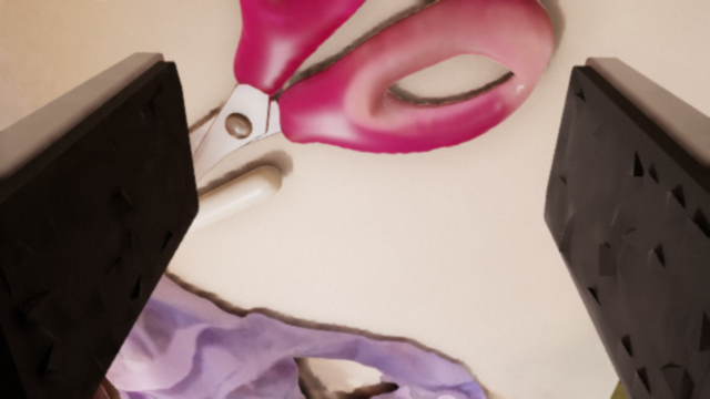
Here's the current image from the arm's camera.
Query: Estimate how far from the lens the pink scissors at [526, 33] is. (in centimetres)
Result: It's roughly 13.5 centimetres from the lens.
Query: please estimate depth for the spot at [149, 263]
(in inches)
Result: The spot at [149, 263] sits about 2.6 inches away.
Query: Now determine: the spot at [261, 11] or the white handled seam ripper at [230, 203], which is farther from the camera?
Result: the white handled seam ripper at [230, 203]
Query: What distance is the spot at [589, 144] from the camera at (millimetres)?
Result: I'd say 66 millimetres.
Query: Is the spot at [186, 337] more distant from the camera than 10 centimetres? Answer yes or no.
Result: yes
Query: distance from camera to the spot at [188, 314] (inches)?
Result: I'd estimate 9.9 inches.
